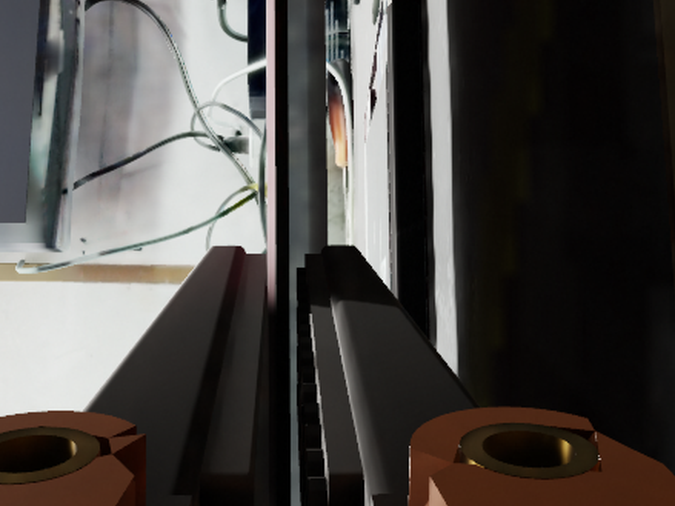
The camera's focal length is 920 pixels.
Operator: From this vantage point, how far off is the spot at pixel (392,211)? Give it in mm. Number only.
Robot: 347
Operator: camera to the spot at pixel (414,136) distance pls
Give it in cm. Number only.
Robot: 34.9
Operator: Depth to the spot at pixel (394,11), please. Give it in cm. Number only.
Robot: 35.7
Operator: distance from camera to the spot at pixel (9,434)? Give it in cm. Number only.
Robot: 4.1
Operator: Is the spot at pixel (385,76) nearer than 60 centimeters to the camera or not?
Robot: yes
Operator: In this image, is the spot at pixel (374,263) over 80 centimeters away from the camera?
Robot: no
